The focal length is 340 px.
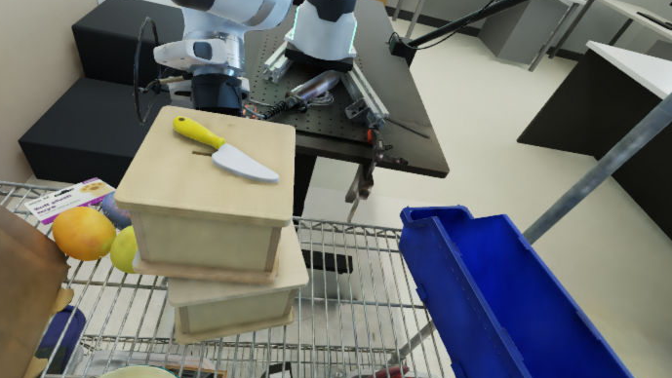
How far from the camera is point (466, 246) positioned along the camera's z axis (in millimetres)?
589

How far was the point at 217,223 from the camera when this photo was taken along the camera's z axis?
30.8 cm

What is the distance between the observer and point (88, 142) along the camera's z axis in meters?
1.275

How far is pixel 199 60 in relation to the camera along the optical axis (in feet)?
1.486

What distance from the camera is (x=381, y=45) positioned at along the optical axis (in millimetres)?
1203

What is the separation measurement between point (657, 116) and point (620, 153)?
6.1 centimetres

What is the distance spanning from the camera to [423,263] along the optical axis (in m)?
0.526

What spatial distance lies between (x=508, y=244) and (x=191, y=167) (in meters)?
0.450

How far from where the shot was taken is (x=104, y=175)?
1.336 metres

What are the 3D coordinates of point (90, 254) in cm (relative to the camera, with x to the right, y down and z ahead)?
(-31.7, 8.5, 42.2)

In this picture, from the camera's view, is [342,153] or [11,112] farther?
[11,112]

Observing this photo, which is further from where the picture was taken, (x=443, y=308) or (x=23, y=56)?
(x=23, y=56)

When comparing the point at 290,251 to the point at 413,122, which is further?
the point at 413,122

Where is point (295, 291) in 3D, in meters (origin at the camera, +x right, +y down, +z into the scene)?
(-0.051, 0.126, 0.411)

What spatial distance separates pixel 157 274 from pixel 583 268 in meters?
2.081

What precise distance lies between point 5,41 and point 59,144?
368mm

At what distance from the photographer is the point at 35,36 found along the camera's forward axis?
126.9 centimetres
